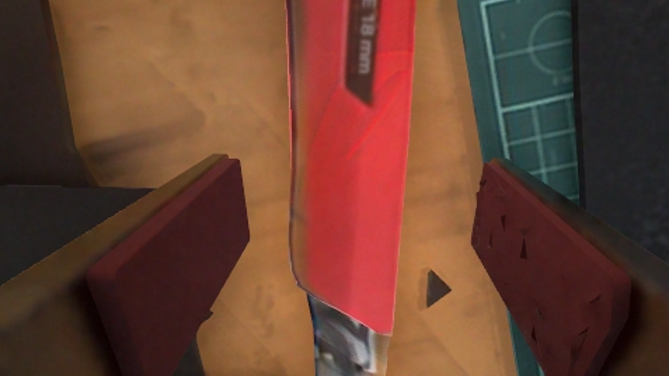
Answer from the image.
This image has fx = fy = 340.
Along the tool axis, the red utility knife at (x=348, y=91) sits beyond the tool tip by 1.6 centimeters.
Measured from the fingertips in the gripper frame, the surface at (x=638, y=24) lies 7.6 centimeters to the right, 3.9 centimeters up and 3.0 centimeters forward.
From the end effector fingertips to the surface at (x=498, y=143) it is 5.0 centimeters.
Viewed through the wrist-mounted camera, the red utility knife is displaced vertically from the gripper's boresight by 2.3 centimeters up.
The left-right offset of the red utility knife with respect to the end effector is 0.3 centimeters to the left.
